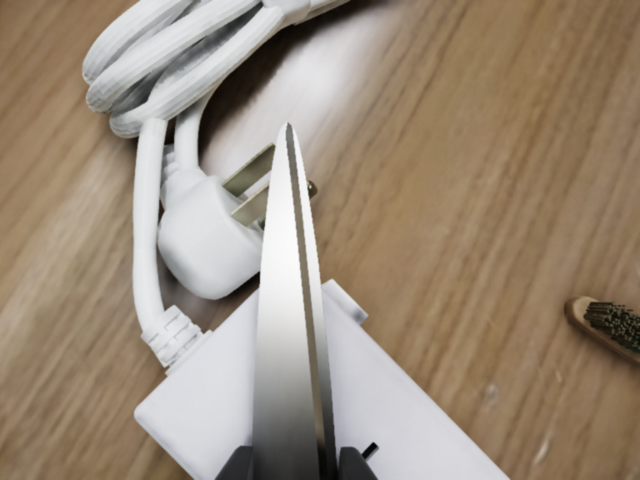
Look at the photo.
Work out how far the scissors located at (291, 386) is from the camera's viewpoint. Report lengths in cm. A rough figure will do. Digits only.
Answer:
10
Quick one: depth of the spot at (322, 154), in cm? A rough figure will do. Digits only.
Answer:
17
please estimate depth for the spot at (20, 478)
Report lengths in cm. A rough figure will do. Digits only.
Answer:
15
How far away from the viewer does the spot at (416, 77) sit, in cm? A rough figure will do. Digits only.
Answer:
18
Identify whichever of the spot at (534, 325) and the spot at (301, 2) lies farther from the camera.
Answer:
spot at (534, 325)
